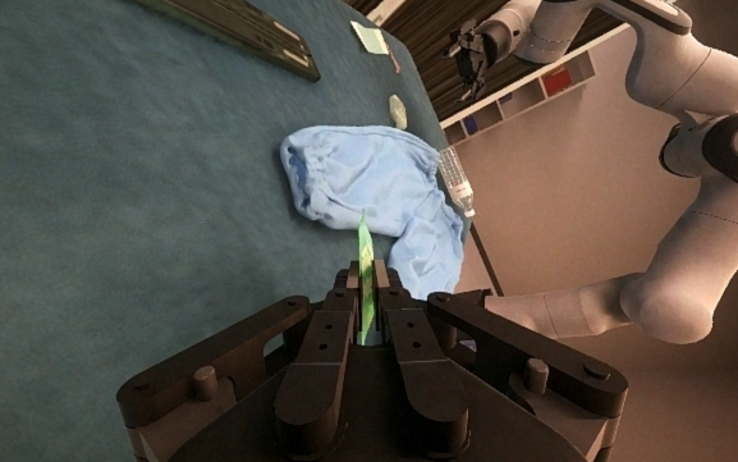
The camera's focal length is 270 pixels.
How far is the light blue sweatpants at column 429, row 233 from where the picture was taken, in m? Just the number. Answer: 0.529
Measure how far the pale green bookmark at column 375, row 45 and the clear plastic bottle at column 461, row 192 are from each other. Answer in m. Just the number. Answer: 0.469
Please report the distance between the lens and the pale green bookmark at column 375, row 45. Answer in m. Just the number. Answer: 0.712
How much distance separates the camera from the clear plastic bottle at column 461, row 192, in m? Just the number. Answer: 0.828
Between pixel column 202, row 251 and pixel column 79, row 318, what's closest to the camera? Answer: pixel column 79, row 318
